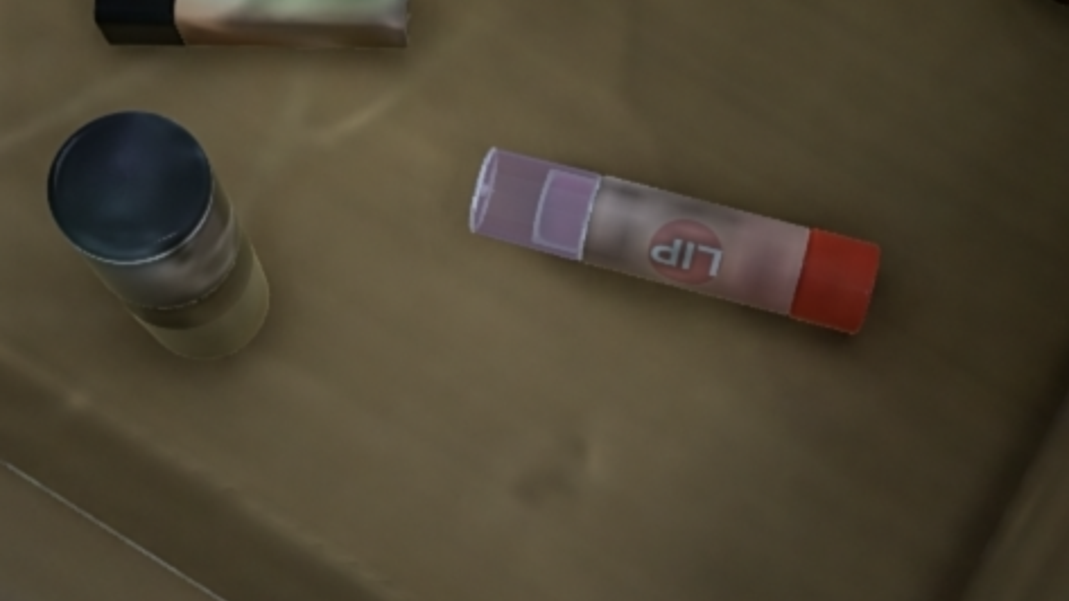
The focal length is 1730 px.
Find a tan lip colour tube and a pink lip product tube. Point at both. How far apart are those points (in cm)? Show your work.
Tan lip colour tube: pixel (222, 7), depth ≈ 31.4 cm
Pink lip product tube: pixel (778, 263), depth ≈ 30.6 cm
Offset across the image ≈ 11.1 cm
Depth offset = 31.4 - 30.6 = 0.8 cm
Straight-line distance = √(offset across the image² + depth offset²) = √(11.1² + 0.8²) = 11.1 cm
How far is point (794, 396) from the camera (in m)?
0.316
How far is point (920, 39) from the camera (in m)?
0.340
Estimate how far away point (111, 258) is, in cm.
25.1
